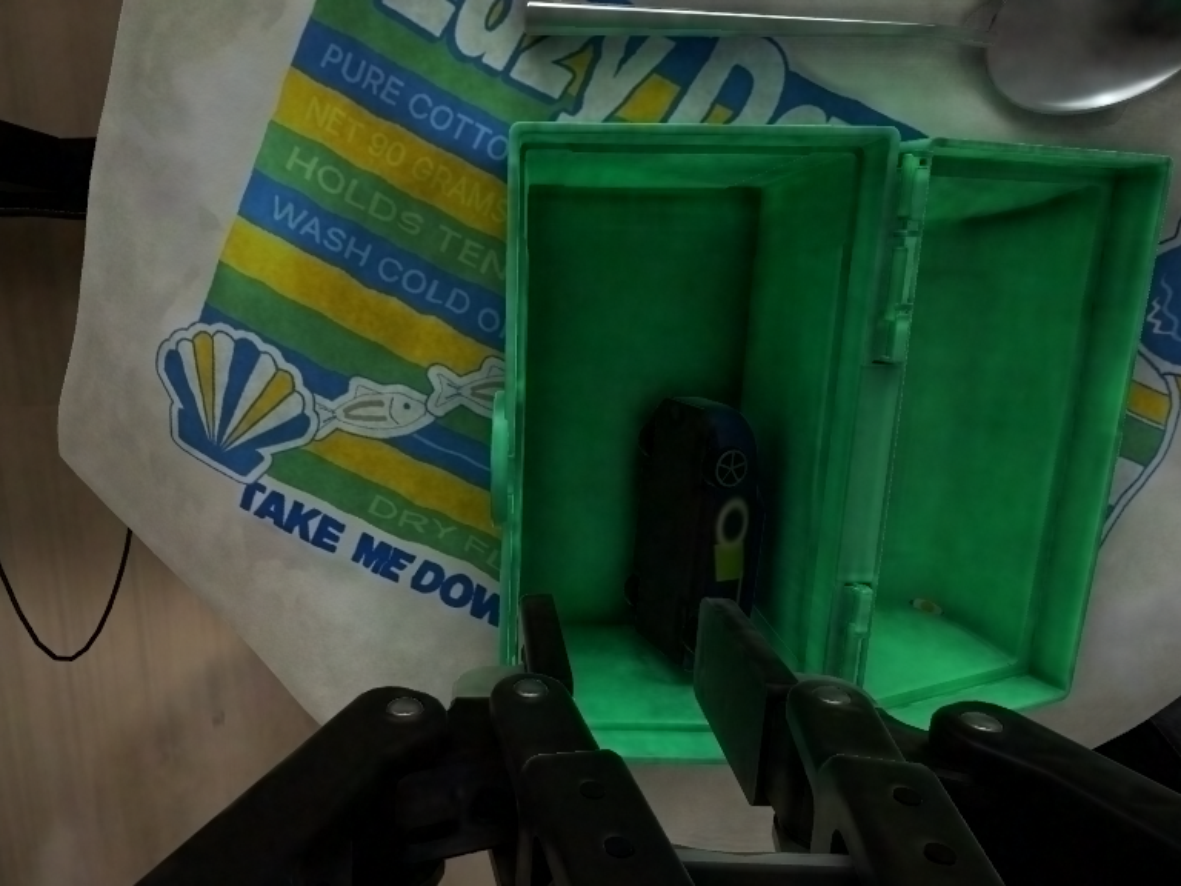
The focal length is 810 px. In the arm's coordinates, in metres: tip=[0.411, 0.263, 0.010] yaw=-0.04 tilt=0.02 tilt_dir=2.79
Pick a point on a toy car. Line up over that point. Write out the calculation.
Toy car: at (681, 549)
Where the gripper would land: (585, 529)
Offset right in the image ≈ 0.022 m
Offset up in the image ≈ 0.004 m
Image right, in the arm's axes = (cos(yaw), sin(yaw)) = (cos(-0.04), sin(-0.04)) = (0.999, -0.040)
Image up, in the arm's axes = (-sin(yaw), cos(yaw)) = (0.040, 0.999)
Move = offset right * image right + offset up * image up = 0.022 * (0.999, -0.040) + 0.004 * (0.040, 0.999) = (0.022, 0.003) m
Goal = tip + move = (0.411, 0.263) + (0.022, 0.003) = (0.433, 0.266) m
Length of the move = sqrt(0.022^2 + 0.003^2) = 0.022 m
Lined up before the move (within 0.02 m)? 0.022 >= 0.02, so no
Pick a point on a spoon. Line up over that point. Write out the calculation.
Spoon: at (1091, 73)
Where the gripper would land: (585, 529)
Offset right in the image ≈ 0.120 m
Offset up in the image ≈ 0.125 m
Image right, in the arm's axes = (cos(yaw), sin(yaw)) = (cos(-0.04), sin(-0.04)) = (0.999, -0.040)
Image up, in the arm's axes = (-sin(yaw), cos(yaw)) = (0.040, 0.999)
Move = offset right * image right + offset up * image up = 0.120 * (0.999, -0.040) + 0.125 * (0.040, 0.999) = (0.125, 0.120) m
Goal = tip + move = (0.411, 0.263) + (0.125, 0.120) = (0.536, 0.383) m
Length of the move = sqrt(0.125^2 + 0.120^2) = 0.173 m
Lined up before the move (within 0.02 m)? 0.173 >= 0.02, so no
